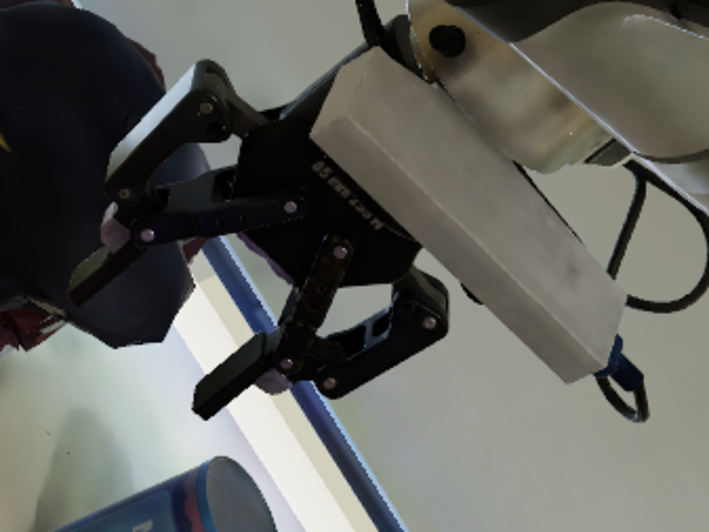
From the viewpoint of this photo, the point at (13, 478) is 1.38 m away.
The distance from the camera to the point at (165, 516) is 1.31 m.
The depth of the point at (636, 24) is 0.75 m.
As the crow flies, the point at (636, 24) to the point at (45, 305) is 0.59 m.
Measured from the camera, the point at (45, 305) is 1.28 m away.
From the camera's viewpoint, the closer of the point at (38, 240) and the point at (560, 112) is the point at (560, 112).
In camera coordinates, the point at (577, 112) has a depth of 0.89 m.
